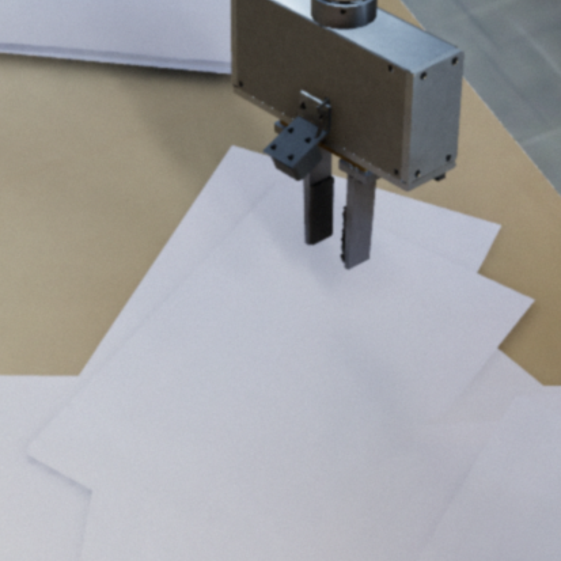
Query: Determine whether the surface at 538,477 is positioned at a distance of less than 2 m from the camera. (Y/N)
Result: Y
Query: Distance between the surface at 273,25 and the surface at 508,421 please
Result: approx. 0.30 m
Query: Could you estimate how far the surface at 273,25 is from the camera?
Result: approx. 1.26 m
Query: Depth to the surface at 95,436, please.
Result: approx. 1.28 m
